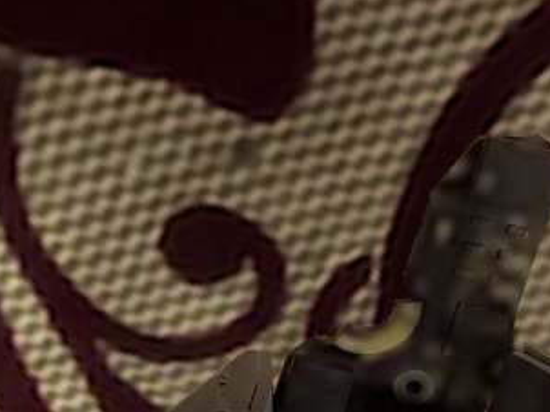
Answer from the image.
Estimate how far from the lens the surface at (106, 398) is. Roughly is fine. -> Estimated at 14 centimetres.
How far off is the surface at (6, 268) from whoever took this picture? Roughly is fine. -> Looks like 13 centimetres.
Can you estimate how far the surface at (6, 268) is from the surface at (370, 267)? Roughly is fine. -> I get 5 centimetres.
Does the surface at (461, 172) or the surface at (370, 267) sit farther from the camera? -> The surface at (370, 267), I'd say.
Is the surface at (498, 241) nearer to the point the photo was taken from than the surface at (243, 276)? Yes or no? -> Yes
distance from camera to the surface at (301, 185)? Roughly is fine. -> The depth is 13 centimetres.
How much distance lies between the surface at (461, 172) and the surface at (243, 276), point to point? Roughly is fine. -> They're about 5 centimetres apart.
